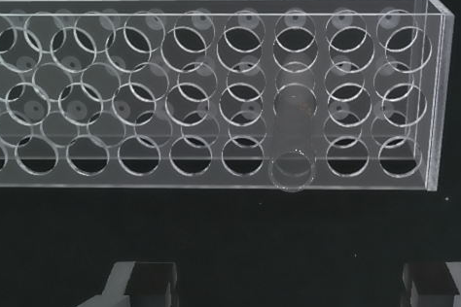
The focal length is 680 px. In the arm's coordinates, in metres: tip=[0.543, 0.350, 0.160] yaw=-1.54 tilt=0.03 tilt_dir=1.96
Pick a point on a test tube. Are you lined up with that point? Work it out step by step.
Test tube: at (291, 176)
Where the gripper would land: (293, 95)
Gap right in the image ~ 0.000 m
Gap up in the image ~ -0.001 m
Image right, in the arm's axes = (cos(yaw), sin(yaw)) = (cos(-1.54), sin(-1.54)) = (0.031, -1.000)
Image up, in the arm's axes = (-sin(yaw), cos(yaw)) = (1.000, 0.031)
Move = gap right * image right + gap up * image up = 0.000 * (0.031, -1.000) + (-0.001) * (1.000, 0.031) = (-0.001, 0.000) m
New position = tip + move = (0.543, 0.350) + (-0.001, 0.000) = (0.542, 0.350) m
Length of the move = sqrt((-0.001)**2 + 0.000**2) = 0.001 m
Lined up (within 0.02 m)? 0.001 < 0.02, so yes
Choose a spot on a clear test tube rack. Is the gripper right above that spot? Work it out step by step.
Clear test tube rack: at (134, 78)
Where the gripper would land: (293, 95)
Gap right in the image ~ -0.069 m
Gap up in the image ~ 0.013 m
Image right, in the arm's axes = (cos(yaw), sin(yaw)) = (cos(-1.54), sin(-1.54)) = (0.031, -1.000)
Image up, in the arm's axes = (-sin(yaw), cos(yaw)) = (1.000, 0.031)
Move = gap right * image right + gap up * image up = -0.069 * (0.031, -1.000) + 0.013 * (1.000, 0.031) = (0.011, 0.069) m
New position = tip + move = (0.543, 0.350) + (0.011, 0.069) = (0.554, 0.419) m
Length of the move = sqrt(0.011**2 + 0.069**2) = 0.070 m
Lined up (within 0.02 m)? 0.070 >= 0.02, so no
